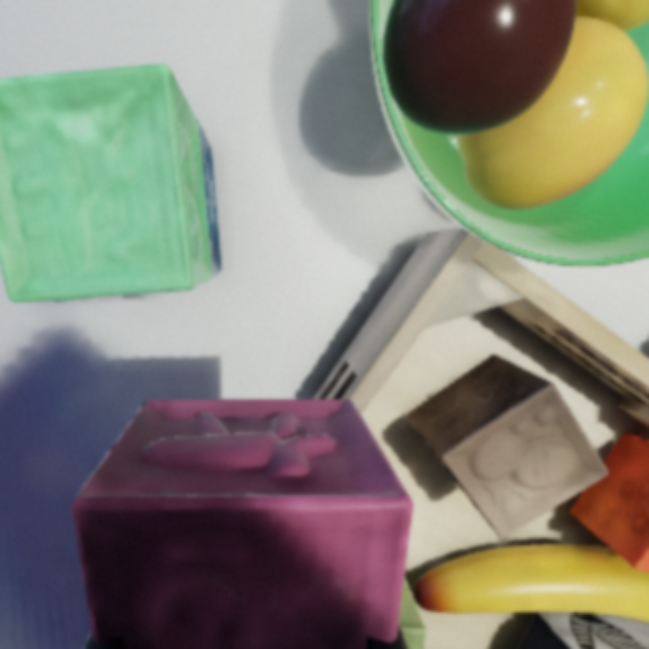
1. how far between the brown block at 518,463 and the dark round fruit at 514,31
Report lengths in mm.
Close to 154 mm.
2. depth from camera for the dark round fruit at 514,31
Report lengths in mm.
It's roughly 161 mm from the lens.
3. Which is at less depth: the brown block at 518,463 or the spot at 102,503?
The spot at 102,503 is nearer the lens.
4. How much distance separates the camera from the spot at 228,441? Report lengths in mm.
It's about 92 mm away.
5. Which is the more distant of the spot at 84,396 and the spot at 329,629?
The spot at 84,396 is more distant.
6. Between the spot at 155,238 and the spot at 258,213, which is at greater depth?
It's the spot at 258,213.
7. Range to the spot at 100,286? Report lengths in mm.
About 138 mm.
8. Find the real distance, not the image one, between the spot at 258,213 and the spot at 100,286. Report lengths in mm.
approx 118 mm
